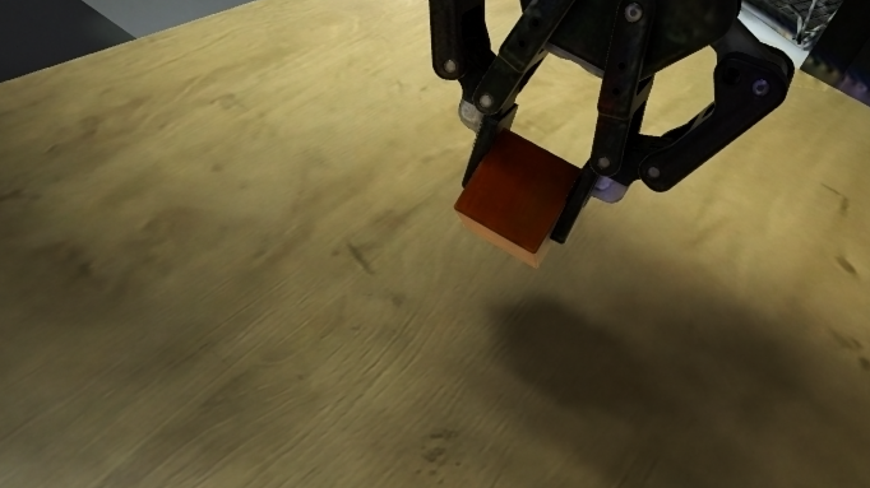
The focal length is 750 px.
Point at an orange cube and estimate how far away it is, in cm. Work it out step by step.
Position in the image: (496, 204)
Opposite edges: (492, 243), (545, 149)
Size in the image = √((545 − 492)² + (243 − 149)²) = 108 px
Physical size ≈ 4.7 cm
Depth = focal length × physical size ÷ size in the image = 750 × 4.7 ÷ 108 = 32.6 cm
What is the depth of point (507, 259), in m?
0.389
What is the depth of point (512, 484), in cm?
29.8
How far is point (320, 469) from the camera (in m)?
0.281
